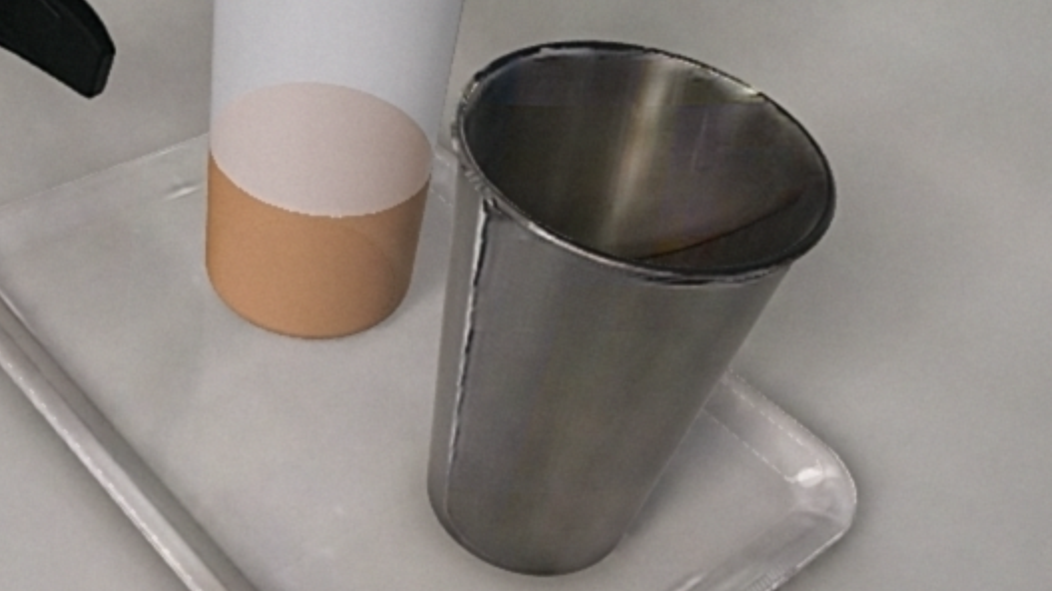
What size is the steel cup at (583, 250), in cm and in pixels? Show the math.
Actual size ≈ 13.1 cm
Edges: (427, 485), (708, 64)
Size in pixels = √((708 − 427)² + (485 − 64)²) = 506 px
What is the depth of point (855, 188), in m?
0.511
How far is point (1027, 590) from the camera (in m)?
0.380
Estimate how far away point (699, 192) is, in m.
0.325
